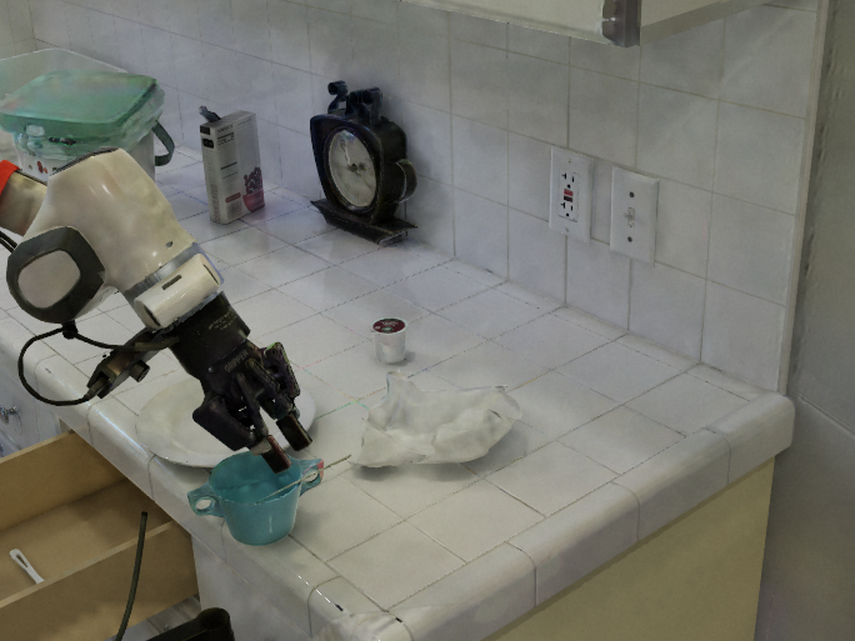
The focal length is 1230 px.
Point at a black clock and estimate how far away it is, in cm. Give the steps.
Location: (358, 159)
Opposite edges: (363, 89), (363, 238)
Apparent size = 238 − 89 = 149 px
Physical size ≈ 23.7 cm
Distance from the camera = focal length × physical size ÷ apparent size = 1230 × 23.7 ÷ 149 = 195.6 cm
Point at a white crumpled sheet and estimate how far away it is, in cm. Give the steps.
Location: (426, 436)
Opposite edges: (368, 416), (502, 436)
Apparent size = √((502 − 368)² + (436 − 416)²) = 135 px
Physical size ≈ 15.3 cm
Distance from the camera = focal length × physical size ÷ apparent size = 1230 × 15.3 ÷ 135 = 139.4 cm
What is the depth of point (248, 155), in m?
2.040
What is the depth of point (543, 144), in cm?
162.4
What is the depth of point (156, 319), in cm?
110.9
